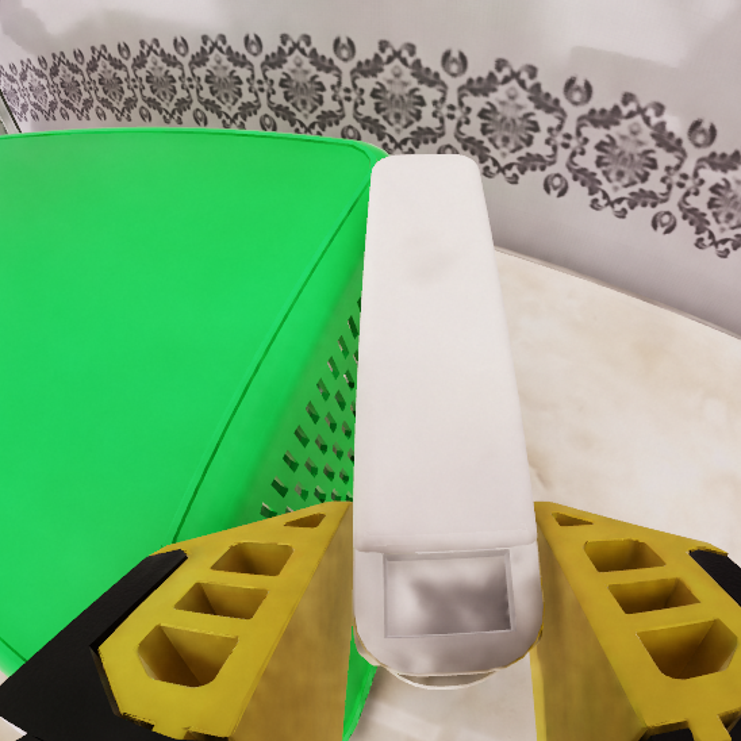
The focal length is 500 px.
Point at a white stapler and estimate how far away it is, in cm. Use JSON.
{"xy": [442, 628], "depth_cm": 6.6}
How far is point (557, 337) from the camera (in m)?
0.244
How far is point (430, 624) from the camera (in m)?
0.067
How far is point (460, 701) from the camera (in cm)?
16.2
